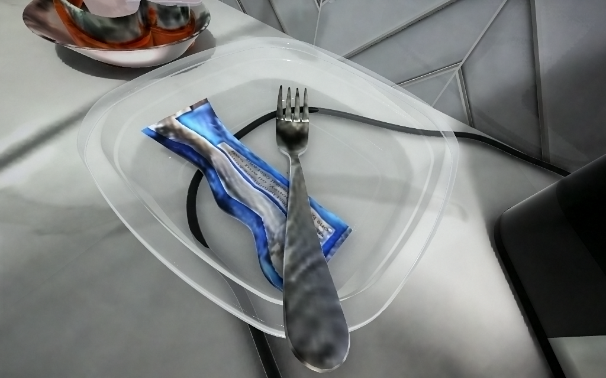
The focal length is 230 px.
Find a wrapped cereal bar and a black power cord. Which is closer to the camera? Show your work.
Wrapped cereal bar: pixel (264, 196), depth ≈ 13.2 cm
Black power cord: pixel (564, 173), depth ≈ 19.8 cm
Depths: 13.2 < 19.8
Closer: wrapped cereal bar
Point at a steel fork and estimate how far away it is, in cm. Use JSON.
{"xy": [312, 338], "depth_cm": 6.2}
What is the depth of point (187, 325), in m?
0.105
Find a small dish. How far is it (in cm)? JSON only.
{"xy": [55, 29], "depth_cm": 18.6}
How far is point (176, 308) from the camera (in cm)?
10.8
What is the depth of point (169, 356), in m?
0.098
